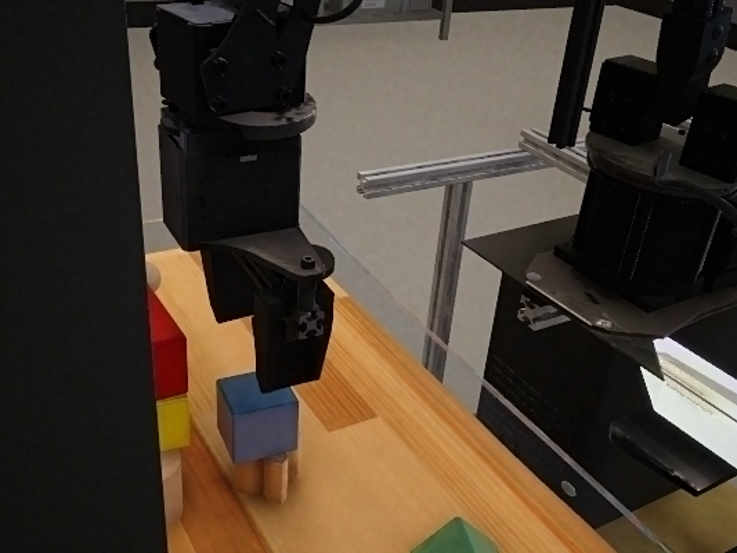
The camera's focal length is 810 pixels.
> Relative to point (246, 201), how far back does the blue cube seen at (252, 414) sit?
about 2.2 inches
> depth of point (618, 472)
about 33.0 inches
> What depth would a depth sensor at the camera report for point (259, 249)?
about 11.8 inches
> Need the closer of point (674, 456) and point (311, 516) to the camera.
point (311, 516)
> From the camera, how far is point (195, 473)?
about 15.7 inches
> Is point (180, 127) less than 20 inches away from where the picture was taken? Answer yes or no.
yes
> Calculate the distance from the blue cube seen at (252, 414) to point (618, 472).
about 23.2 inches
